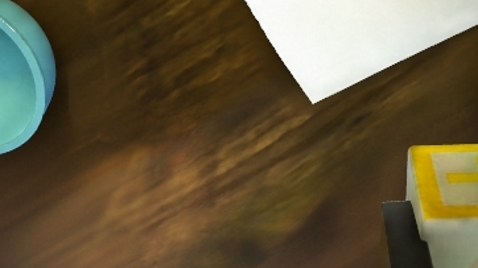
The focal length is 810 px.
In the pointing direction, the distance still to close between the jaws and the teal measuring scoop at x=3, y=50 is 0.163 metres.
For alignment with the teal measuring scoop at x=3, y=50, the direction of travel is left.
